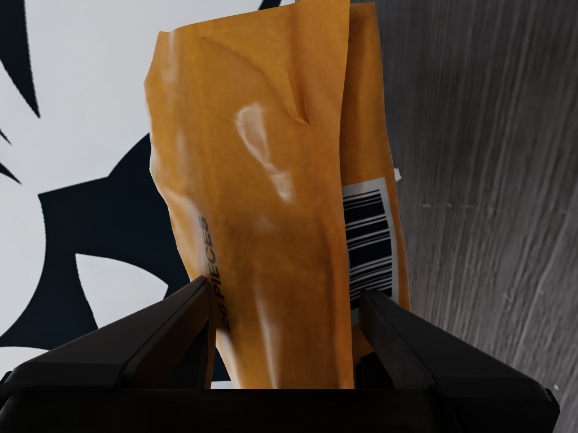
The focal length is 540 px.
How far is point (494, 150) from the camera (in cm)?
21.1
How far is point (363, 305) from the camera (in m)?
0.136
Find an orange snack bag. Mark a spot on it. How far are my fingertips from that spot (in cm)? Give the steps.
Where the fingertips would meet: pixel (283, 298), depth: about 16.2 cm
Orange snack bag: pixel (226, 119), depth: about 12.5 cm
Ahead = object depth - fingertip depth = 12.5 - 16.2 = -3.7 cm
Right of the fingertips: about -1.3 cm
Down from the fingertips: about -4.7 cm
Straight-line distance = sqrt(ahead^2 + right^2 + down^2) = sqrt((-3.7)^2 + (-1.3)^2 + (-4.7)^2) = 6.1 cm
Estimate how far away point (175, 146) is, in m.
0.140
